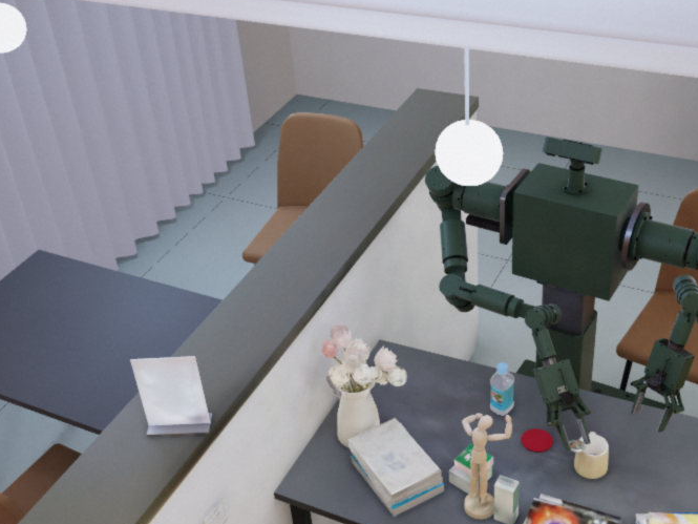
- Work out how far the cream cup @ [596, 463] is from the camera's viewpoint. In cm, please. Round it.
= 265
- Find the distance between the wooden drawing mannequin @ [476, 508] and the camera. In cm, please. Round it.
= 261
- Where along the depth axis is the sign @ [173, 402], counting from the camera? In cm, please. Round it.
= 231
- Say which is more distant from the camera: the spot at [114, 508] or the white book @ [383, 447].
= white book @ [383, 447]
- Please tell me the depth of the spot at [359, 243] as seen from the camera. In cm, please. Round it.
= 291
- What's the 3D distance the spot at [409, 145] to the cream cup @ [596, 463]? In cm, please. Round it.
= 125
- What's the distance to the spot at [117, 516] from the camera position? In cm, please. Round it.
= 215
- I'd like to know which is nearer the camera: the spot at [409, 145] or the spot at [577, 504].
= spot at [577, 504]
